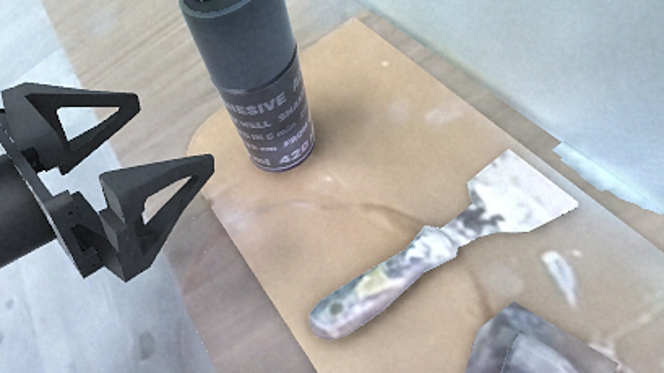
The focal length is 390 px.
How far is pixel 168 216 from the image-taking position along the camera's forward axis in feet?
0.706

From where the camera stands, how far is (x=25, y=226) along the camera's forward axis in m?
0.165

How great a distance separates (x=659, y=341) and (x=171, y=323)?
31.5cm

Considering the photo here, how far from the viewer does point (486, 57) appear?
36.4 cm

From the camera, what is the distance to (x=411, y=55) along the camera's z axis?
41.3 centimetres

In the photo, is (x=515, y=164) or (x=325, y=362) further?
(x=515, y=164)

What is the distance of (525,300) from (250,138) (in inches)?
8.65

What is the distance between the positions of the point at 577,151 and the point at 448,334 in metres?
0.163

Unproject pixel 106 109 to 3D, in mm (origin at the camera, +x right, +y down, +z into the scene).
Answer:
(-280, -95, 427)

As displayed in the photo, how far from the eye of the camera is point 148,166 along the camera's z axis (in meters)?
0.191

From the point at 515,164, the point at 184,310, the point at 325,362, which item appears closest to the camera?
the point at 325,362

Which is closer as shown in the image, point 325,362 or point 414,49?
point 325,362

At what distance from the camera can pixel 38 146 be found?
0.176 m

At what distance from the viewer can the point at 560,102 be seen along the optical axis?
1.100 ft

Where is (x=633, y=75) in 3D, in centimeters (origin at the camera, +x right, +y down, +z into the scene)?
(15.3, -5.7, 28.6)

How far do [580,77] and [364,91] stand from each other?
0.491 feet

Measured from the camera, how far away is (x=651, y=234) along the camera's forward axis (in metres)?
0.318
